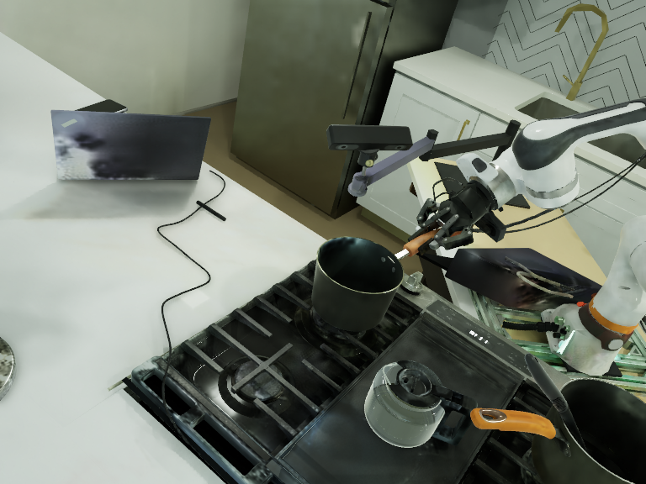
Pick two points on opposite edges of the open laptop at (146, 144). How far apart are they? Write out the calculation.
True size ≈ 32.2 cm
Edge pixels: (54, 144), (206, 144)
Size in pixels = 206 - 54 = 152 px
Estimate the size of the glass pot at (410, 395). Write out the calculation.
True size ≈ 16.9 cm
Edge pixels: (372, 381), (460, 440)
Size in pixels = √((460 - 372)² + (440 - 381)²) = 106 px
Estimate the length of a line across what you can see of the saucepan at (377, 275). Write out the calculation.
True size ≈ 15.9 cm
Edge pixels: (374, 242), (381, 320)
Size in pixels = √((381 - 374)² + (320 - 242)²) = 78 px
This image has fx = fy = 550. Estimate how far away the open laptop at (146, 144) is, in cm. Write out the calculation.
Depth = focal length × true size / size in pixels = 550 × 32.2 / 152 = 116.5 cm
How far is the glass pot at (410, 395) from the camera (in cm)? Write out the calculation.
Depth = focal length × true size / size in pixels = 550 × 16.9 / 106 = 87.7 cm
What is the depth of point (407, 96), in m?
2.586
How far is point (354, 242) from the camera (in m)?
1.109
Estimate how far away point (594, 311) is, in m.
1.332
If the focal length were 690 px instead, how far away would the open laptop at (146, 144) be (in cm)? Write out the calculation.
Depth = focal length × true size / size in pixels = 690 × 32.2 / 152 = 146.2 cm
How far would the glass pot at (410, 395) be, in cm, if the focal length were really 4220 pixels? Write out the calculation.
Depth = focal length × true size / size in pixels = 4220 × 16.9 / 106 = 672.8 cm
